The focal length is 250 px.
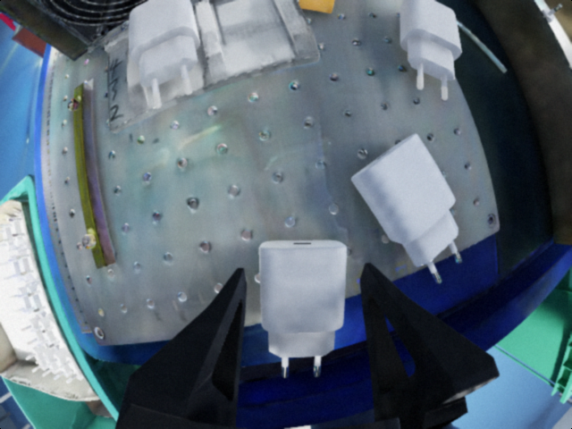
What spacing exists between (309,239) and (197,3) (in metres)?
0.174

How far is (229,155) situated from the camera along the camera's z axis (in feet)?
0.432

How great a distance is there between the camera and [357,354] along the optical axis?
0.239 metres

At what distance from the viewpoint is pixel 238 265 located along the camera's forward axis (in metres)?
0.133

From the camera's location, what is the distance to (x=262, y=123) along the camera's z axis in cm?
13.1

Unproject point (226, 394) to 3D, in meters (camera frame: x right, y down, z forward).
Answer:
(-0.026, 0.078, 0.085)

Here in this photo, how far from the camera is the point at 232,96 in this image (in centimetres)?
13.1

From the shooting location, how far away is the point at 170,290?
0.133 metres

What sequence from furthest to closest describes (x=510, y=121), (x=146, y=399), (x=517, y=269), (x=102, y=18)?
1. (x=517, y=269)
2. (x=510, y=121)
3. (x=102, y=18)
4. (x=146, y=399)

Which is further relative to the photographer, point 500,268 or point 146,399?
point 500,268

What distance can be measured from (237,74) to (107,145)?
0.099 m

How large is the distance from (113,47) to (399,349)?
0.383 meters

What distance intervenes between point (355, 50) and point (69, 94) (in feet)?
0.738

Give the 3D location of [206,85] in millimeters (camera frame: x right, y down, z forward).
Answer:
(-46, -74, 123)

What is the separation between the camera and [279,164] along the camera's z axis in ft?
0.433

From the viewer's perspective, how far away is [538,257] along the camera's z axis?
23.4 cm

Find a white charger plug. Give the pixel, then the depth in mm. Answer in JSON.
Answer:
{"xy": [303, 285], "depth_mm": 104}

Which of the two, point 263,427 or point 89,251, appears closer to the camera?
point 89,251
